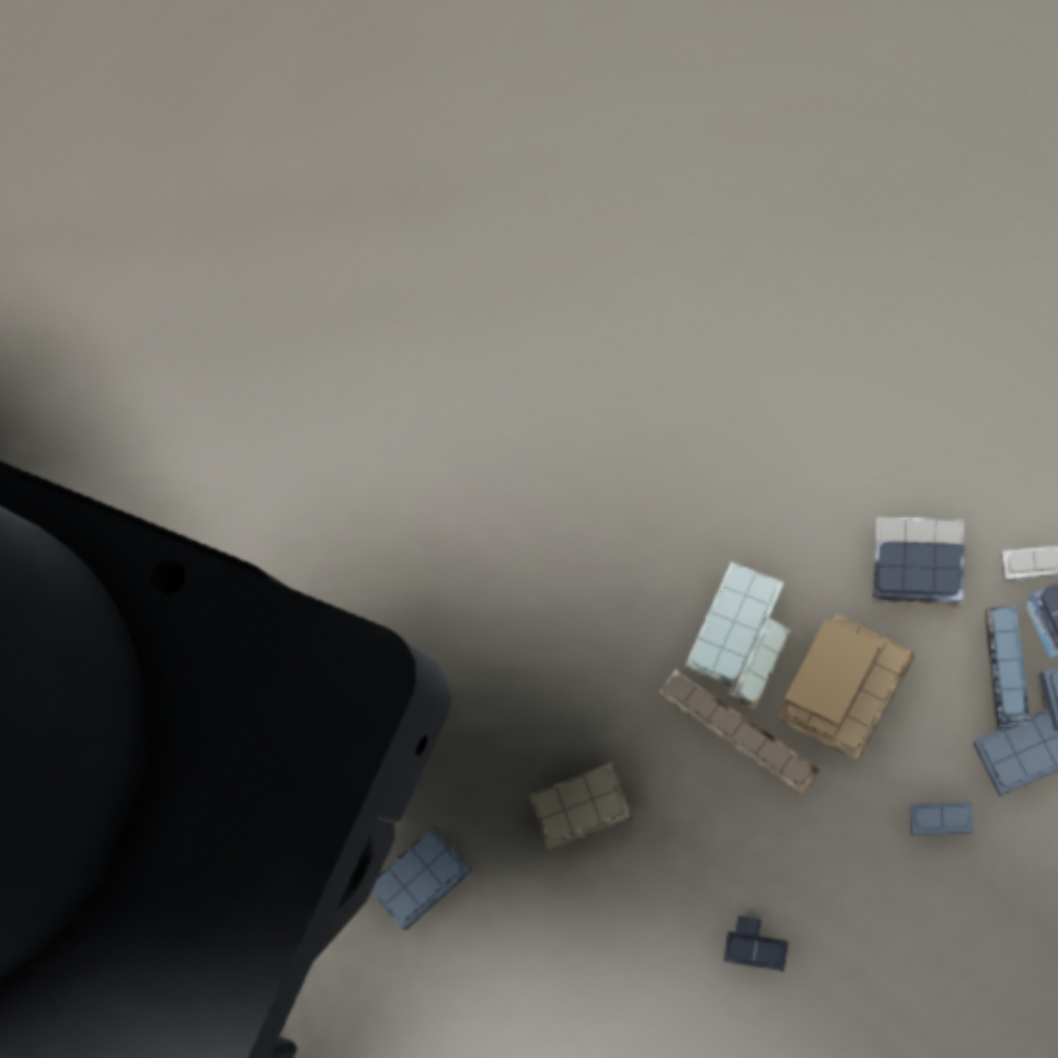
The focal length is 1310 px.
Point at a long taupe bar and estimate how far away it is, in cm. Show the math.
Location: (715, 712)
Edge pixels: (667, 680), (810, 781)
Size in the image = √((810 - 667)² + (781 - 680)²) = 175 px
Real size ≈ 4.7 cm
Depth = focal length · real size / size in the image = 1310 · 4.7 / 175 = 35.2 cm
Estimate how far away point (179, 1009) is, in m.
0.135
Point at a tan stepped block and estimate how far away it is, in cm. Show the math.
Location: (846, 664)
Edge pixels: (811, 714), (852, 632)
Size in the image = √((852 - 811)² + (714 - 632)²) = 92 px
Real size ≈ 2.4 cm
Depth = focal length · real size / size in the image = 1310 · 2.4 / 92 = 34.2 cm
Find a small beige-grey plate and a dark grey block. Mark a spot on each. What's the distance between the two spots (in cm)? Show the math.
Small beige-grey plate: pixel (581, 811), depth ≈ 34.9 cm
Dark grey block: pixel (892, 560), depth ≈ 35.2 cm
Offset across the image ≈ 10.7 cm
Depth offset = 35.2 - 34.9 = 0.3 cm
Total distance = √(offset across the image² + depth offset²) = √(10.7² + 0.3²) = 10.7 cm
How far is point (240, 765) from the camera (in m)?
0.139
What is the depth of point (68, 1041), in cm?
13.6
